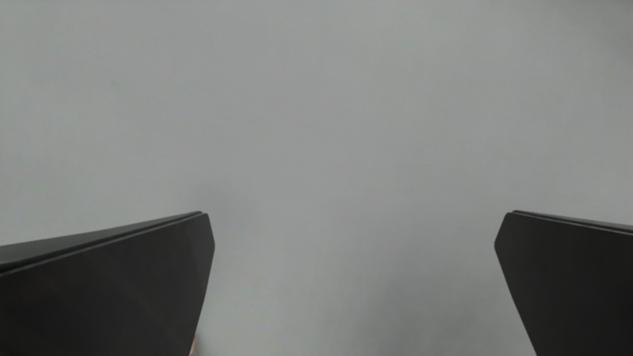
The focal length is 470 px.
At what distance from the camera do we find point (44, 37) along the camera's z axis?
0.31m

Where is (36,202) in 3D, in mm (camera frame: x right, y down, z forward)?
(-191, 17, 319)

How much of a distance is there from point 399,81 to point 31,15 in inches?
9.73

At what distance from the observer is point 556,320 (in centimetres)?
8.2

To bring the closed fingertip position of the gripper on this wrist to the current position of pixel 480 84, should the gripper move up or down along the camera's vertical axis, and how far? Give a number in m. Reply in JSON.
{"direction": "up", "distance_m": 0.073}

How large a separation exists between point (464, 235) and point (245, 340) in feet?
0.55

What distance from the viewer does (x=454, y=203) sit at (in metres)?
0.32

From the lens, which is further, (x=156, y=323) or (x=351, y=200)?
(x=351, y=200)

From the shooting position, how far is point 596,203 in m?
0.32

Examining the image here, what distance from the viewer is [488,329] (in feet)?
1.07

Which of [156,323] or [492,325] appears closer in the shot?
[156,323]

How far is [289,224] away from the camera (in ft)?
1.05

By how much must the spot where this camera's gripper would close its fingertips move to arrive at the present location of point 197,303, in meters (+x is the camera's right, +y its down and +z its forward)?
(-0.033, 0.014, -0.011)

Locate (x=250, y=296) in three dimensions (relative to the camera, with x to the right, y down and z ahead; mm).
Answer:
(-46, 82, 324)

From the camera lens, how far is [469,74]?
31.2cm

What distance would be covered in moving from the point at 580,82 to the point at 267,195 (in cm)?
22.3

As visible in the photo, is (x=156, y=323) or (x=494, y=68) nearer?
(x=156, y=323)

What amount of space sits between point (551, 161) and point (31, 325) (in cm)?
33.1

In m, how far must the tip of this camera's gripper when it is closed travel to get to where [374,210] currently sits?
0.22

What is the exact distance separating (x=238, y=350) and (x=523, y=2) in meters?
0.30

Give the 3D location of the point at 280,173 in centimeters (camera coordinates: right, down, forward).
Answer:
(-2.5, -0.3, 31.7)

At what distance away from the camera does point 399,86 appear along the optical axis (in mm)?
313

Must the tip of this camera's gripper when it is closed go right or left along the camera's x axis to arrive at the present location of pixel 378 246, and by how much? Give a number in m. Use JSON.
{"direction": "right", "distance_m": 0.033}

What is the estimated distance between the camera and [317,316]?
1.067 ft

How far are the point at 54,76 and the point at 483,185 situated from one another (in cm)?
29.7
